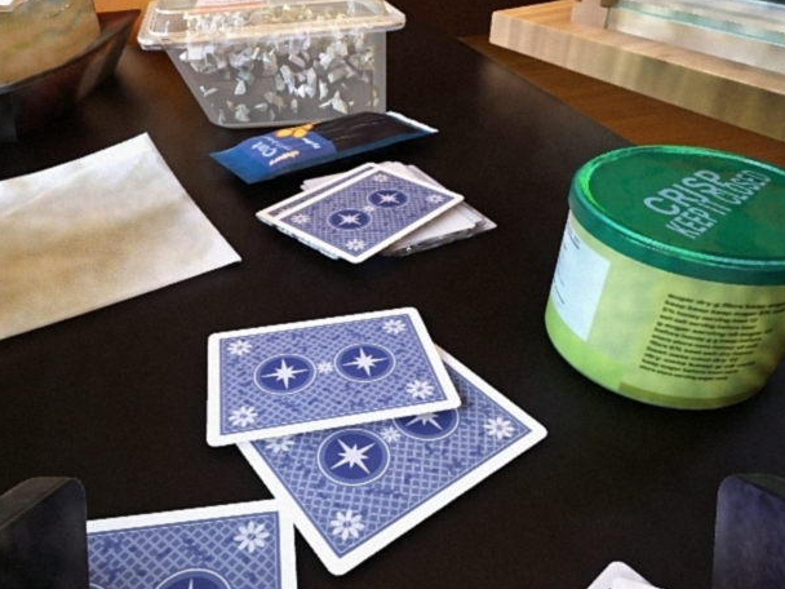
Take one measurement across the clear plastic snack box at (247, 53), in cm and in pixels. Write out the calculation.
Actual size ≈ 14.9 cm
Edges: (169, 56), (385, 48)
Size in pixels = √((385 - 169)² + (56 - 48)²) = 216 px
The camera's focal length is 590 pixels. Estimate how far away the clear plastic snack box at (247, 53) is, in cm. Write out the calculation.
Depth = focal length × actual size / size in pixels = 590 × 14.9 / 216 = 40.7 cm
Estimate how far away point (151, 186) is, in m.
0.333
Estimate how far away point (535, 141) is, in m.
0.400
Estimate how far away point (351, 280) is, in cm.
27.6
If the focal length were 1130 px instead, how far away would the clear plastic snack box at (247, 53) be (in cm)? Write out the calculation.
Depth = focal length × actual size / size in pixels = 1130 × 14.9 / 216 = 77.9 cm
